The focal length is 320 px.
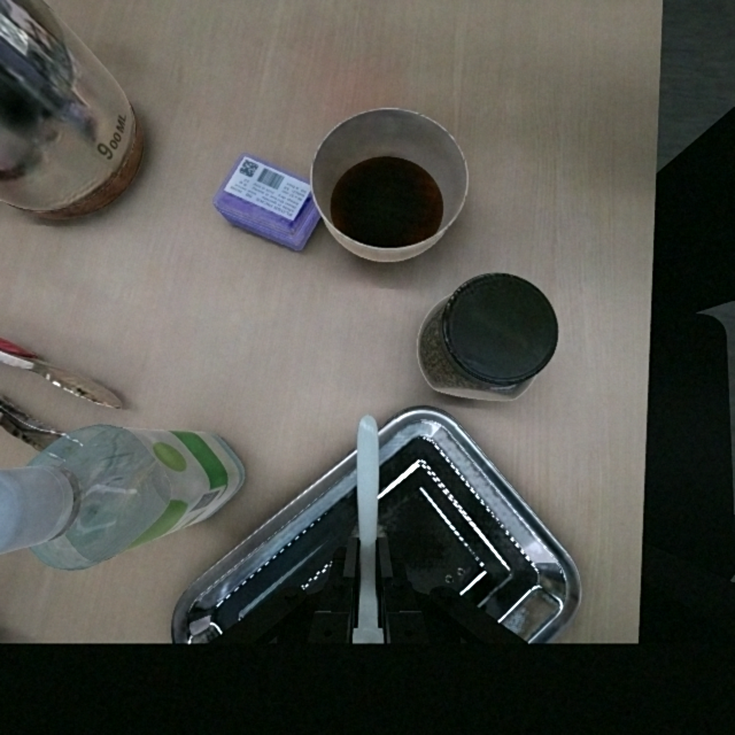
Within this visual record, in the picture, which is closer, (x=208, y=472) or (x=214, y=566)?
(x=208, y=472)

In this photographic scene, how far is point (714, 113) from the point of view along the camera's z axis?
112.0 centimetres

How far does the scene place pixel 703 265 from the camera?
0.370m

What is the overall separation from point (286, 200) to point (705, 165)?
45.3 cm

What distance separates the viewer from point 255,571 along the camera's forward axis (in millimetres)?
248

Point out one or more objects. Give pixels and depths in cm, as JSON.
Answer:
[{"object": "purple plastic box", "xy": [278, 214], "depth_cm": 26.5}, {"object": "clear bottle", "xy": [152, 467], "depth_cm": 16.6}, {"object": "coffee bowl", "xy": [407, 176], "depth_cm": 27.9}]

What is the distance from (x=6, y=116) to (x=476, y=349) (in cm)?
34.1

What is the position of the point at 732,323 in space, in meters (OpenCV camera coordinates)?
(1.132, -0.137, 1.002)

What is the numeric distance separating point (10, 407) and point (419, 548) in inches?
13.82

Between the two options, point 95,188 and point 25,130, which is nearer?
point 25,130

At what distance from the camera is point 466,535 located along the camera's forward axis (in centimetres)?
25.1

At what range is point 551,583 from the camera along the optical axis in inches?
9.40

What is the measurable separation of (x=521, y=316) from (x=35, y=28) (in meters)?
0.364

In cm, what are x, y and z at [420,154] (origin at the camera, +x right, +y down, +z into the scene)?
(4.5, -18.0, 27.3)

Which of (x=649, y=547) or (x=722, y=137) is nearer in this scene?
(x=722, y=137)

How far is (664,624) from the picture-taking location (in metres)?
0.334

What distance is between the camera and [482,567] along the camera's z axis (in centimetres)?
24.8

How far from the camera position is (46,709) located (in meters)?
0.022
